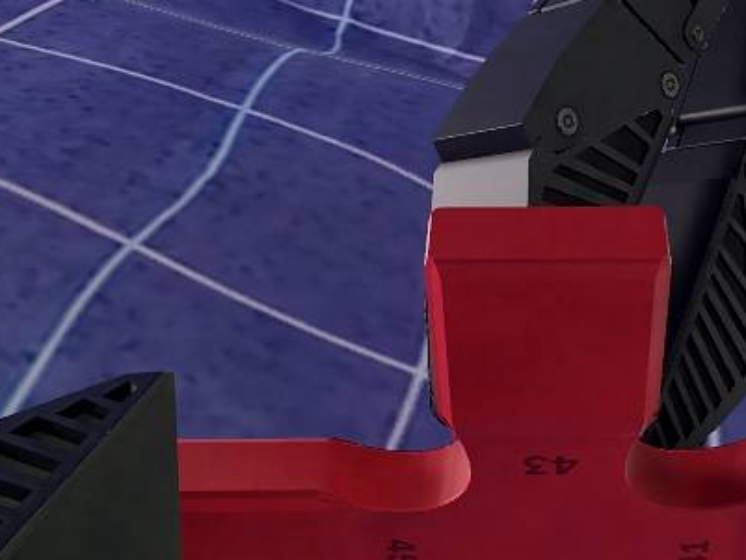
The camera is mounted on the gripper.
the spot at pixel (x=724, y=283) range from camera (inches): 8.8
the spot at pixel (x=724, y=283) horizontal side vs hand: right
